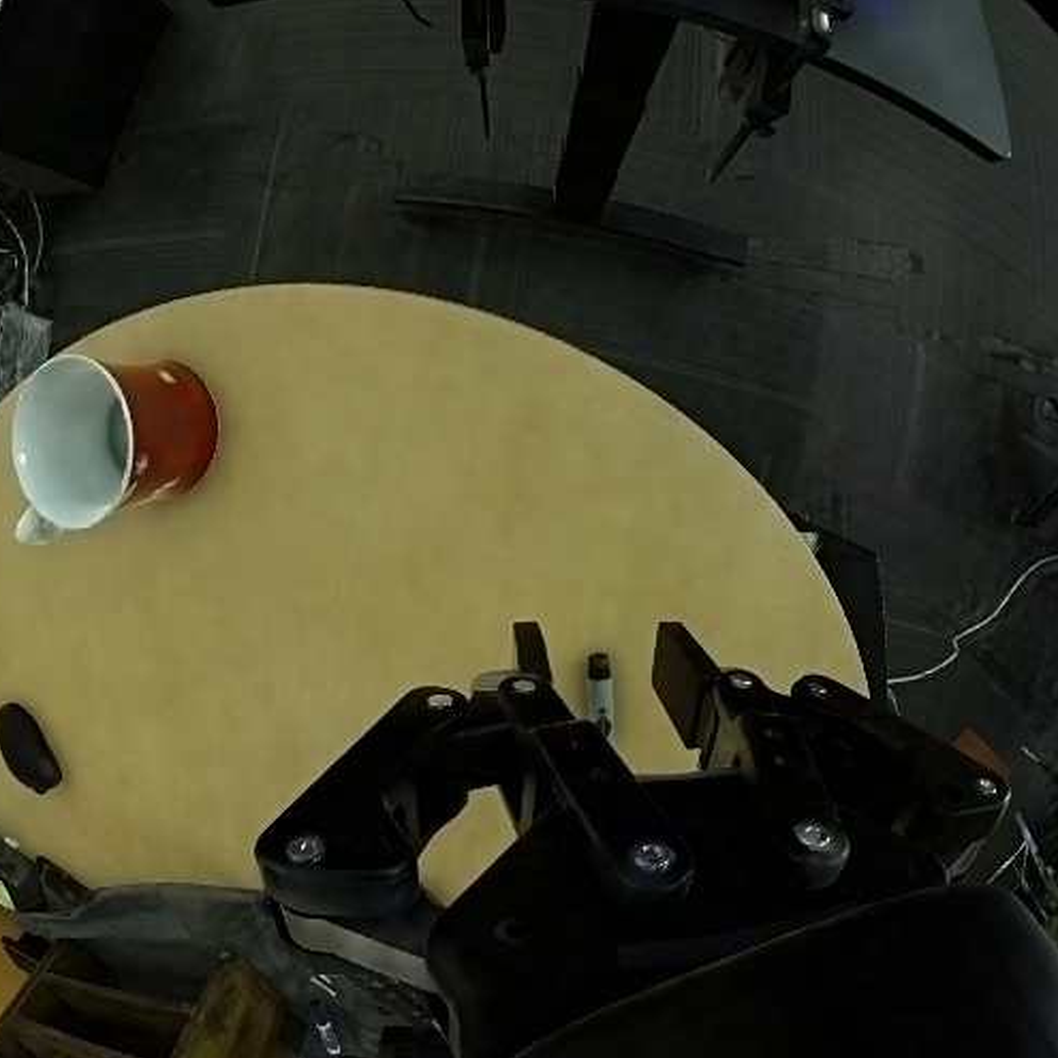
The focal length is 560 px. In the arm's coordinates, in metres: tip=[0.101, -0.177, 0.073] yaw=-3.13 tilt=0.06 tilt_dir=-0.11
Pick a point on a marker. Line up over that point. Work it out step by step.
Marker: pixel (595, 685)
Where the gripper would land: (555, 531)
Gap right in the image ≈ 0.028 m
Gap up in the image ≈ -0.091 m
Image right, in the arm's axes = (cos(yaw), sin(yaw)) = (cos(-3.13), sin(-3.13)) = (-1.000, -0.012)
Image up, in the arm's axes = (-sin(yaw), cos(yaw)) = (0.012, -1.000)
Move = gap right * image right + gap up * image up = 0.028 * (-1.000, -0.012) + (-0.091) * (0.012, -1.000) = (-0.029, 0.091) m
Target = tip + move = (0.101, -0.177) + (-0.029, 0.091) = (0.072, -0.086) m
Distance to move = sqrt((-0.029)^2 + 0.091^2) = 0.096 m
Lined up to begin with (within 0.02 m)? 0.096 >= 0.02, so no
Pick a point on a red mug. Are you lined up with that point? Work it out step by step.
Red mug: pixel (65, 437)
Where the gripper would land: (555, 531)
Gap right in the image ≈ -0.286 m
Gap up in the image ≈ 0.071 m
Image right, in the arm's axes = (cos(yaw), sin(yaw)) = (cos(-3.13), sin(-3.13)) = (-1.000, -0.012)
Image up, in the arm's axes = (-sin(yaw), cos(yaw)) = (0.012, -1.000)
Move = gap right * image right + gap up * image up = -0.286 * (-1.000, -0.012) + 0.071 * (0.012, -1.000) = (0.287, -0.068) m
Target = tip + move = (0.101, -0.177) + (0.287, -0.068) = (0.388, -0.245) m
Distance to move = sqrt(0.287^2 + (-0.068)^2) = 0.295 m
Lined up (within 0.02 m)? 0.295 >= 0.02, so no
